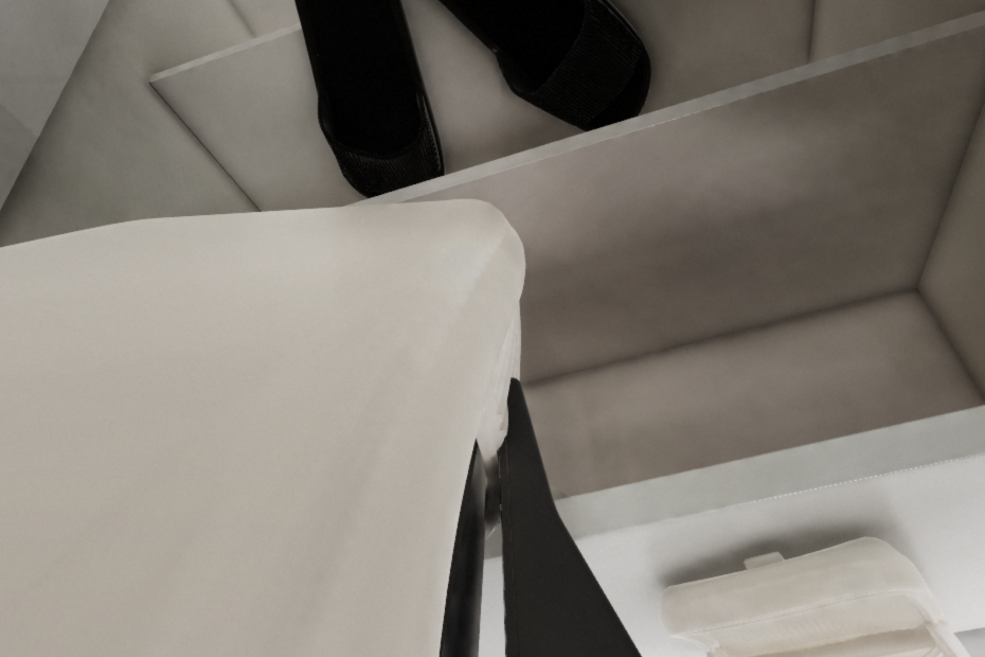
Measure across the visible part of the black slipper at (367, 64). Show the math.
Real span ≈ 9.1 cm
Edge pixels: (314, 79), (416, 52)
Apparent span = sqrt((416 - 314)^2 + (79 - 52)^2) = 106 px
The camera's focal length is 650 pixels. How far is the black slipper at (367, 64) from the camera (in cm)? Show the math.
Depth = focal length * real span / apparent span = 650 * 9.1 / 106 = 55.8 cm
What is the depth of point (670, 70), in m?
0.611
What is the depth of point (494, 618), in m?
0.219
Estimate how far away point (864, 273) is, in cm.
49.4
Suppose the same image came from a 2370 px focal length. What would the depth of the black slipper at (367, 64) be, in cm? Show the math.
Depth = focal length * real span / apparent span = 2370 * 9.1 / 106 = 203.5 cm
